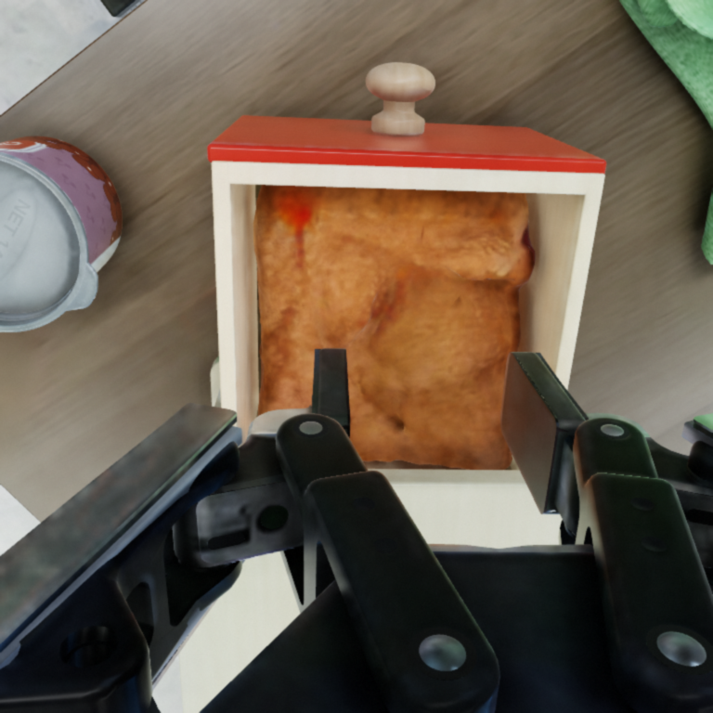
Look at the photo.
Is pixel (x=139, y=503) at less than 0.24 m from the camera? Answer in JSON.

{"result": true}

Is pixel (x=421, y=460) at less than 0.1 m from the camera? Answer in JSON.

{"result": false}

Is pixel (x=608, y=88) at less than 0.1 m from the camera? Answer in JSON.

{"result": false}

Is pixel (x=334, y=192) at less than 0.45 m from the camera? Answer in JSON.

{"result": true}

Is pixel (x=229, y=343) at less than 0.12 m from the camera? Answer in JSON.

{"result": false}

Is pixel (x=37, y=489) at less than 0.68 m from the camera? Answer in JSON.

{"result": true}

